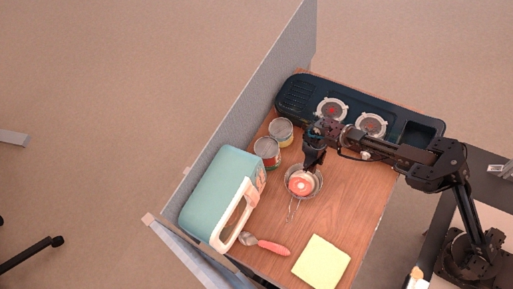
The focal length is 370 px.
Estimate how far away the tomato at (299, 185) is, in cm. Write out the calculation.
Real size ~ 6.2 cm
Endpoints: (289, 181), (310, 191)
Size in pixels = sqrt((310 - 289)**2 + (191 - 181)**2) = 23 px
Distance = focal length * real size / size in pixels = 370 * 6.2 / 23 = 99.7 cm
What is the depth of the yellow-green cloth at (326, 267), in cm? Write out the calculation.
Real size ~ 10.4 cm
Endpoints: (302, 252), (341, 277)
Size in pixels = sqrt((341 - 302)**2 + (277 - 252)**2) = 46 px
Distance = focal length * real size / size in pixels = 370 * 10.4 / 46 = 83.7 cm
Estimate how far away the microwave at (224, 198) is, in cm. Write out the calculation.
Real size ~ 22.7 cm
Endpoints: (199, 240), (252, 154)
Size in pixels = sqrt((252 - 199)**2 + (240 - 154)**2) = 101 px
Distance = focal length * real size / size in pixels = 370 * 22.7 / 101 = 83.2 cm
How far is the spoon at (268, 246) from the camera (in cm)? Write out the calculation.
Real size ~ 13.5 cm
Endpoints: (238, 235), (289, 255)
Size in pixels = sqrt((289 - 238)**2 + (255 - 235)**2) = 55 px
Distance = focal length * real size / size in pixels = 370 * 13.5 / 55 = 90.8 cm
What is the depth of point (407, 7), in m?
2.143
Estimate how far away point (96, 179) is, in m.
1.881
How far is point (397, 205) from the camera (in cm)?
162.8
